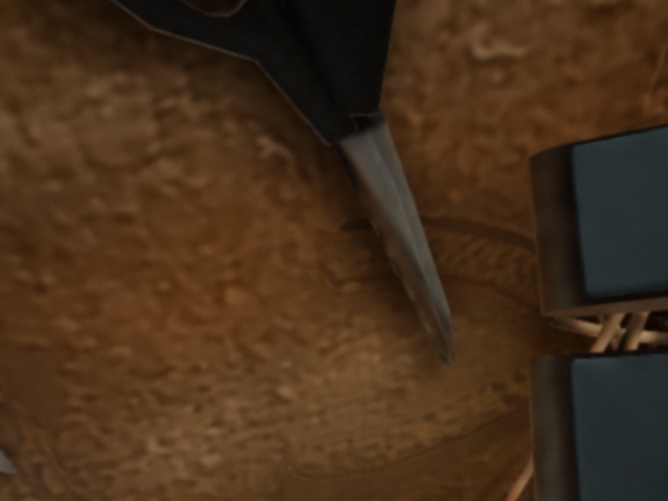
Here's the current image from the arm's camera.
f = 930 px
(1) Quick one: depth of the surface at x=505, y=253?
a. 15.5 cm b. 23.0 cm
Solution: b
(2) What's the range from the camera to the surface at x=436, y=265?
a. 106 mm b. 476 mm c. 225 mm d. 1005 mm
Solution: c
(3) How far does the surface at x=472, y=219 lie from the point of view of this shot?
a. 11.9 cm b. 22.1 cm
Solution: b
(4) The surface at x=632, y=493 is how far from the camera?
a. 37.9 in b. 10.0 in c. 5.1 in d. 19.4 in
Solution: c
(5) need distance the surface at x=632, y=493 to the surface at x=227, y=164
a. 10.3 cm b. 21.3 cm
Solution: a
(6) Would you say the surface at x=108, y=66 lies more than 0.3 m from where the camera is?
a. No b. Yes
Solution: a
